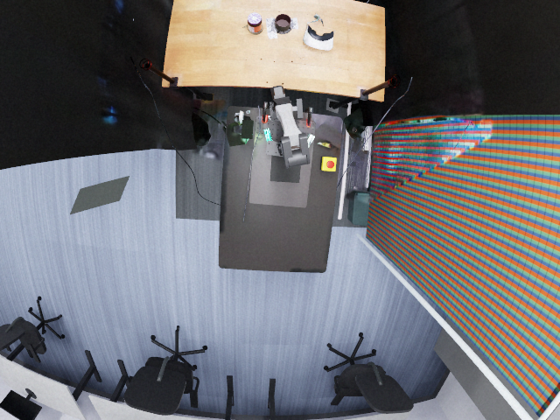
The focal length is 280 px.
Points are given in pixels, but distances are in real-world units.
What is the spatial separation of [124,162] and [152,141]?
119.0 cm

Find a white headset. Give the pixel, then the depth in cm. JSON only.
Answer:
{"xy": [313, 38], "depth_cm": 120.9}

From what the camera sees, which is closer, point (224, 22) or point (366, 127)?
point (224, 22)

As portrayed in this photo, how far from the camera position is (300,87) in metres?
1.32

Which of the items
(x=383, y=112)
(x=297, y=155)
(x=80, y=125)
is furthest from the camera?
(x=383, y=112)

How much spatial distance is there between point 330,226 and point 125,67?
129.7cm

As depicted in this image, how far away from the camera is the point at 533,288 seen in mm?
634

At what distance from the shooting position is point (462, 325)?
100.2 centimetres

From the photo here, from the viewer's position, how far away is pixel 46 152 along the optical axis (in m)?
0.51

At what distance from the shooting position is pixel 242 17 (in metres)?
1.21

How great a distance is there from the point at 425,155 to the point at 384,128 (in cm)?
58.1

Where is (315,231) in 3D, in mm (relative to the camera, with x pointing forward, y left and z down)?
(1529, -198, 120)

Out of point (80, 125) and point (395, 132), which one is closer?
point (80, 125)

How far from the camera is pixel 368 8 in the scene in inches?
48.12

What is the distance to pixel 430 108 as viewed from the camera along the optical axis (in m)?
1.17

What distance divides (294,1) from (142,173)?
181.9 centimetres

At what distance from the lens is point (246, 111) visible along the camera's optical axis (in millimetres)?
1350

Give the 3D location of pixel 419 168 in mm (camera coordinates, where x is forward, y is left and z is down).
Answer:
(1454, -811, -241)
